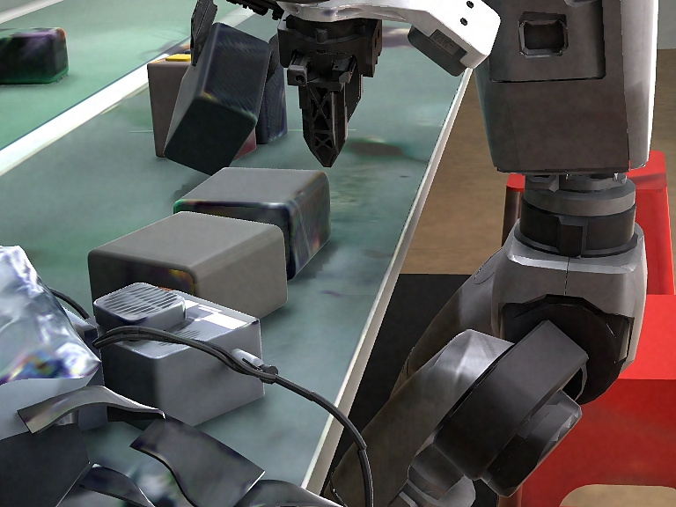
Q: In this picture, how far from the camera is the black cable at [358, 437]?
A: About 63.9cm
Q: How much distance lies between the dark grey curved strip at [203, 480] and the spot at pixel [468, 373], point to point?
A: About 36.1cm
Q: Could you work out the distance between the spot at pixel [428, 174] and the black cable at [358, 437]?
A: About 56.6cm
